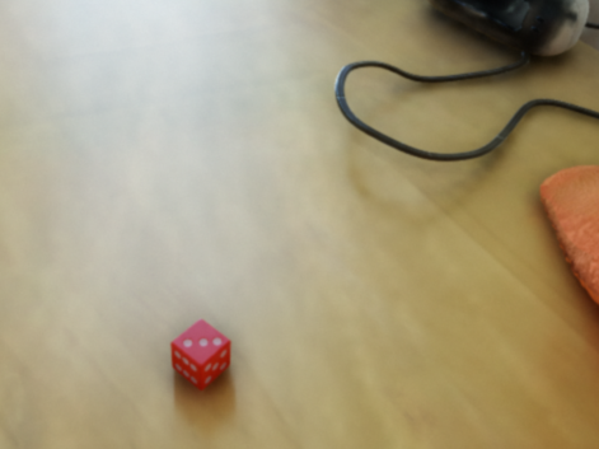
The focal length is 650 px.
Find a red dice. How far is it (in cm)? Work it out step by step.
Location: (210, 354)
Edges: (180, 373), (220, 333)
Apparent size = √((220 − 180)² + (373 − 333)²) = 57 px
True size ≈ 2.0 cm
Distance from the camera = focal length × true size / apparent size = 650 × 2.0 / 57 = 22.8 cm
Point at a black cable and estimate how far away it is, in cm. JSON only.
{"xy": [352, 118], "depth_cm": 30.9}
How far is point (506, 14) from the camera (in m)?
0.42
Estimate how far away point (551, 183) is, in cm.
31.5
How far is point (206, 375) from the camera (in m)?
0.22
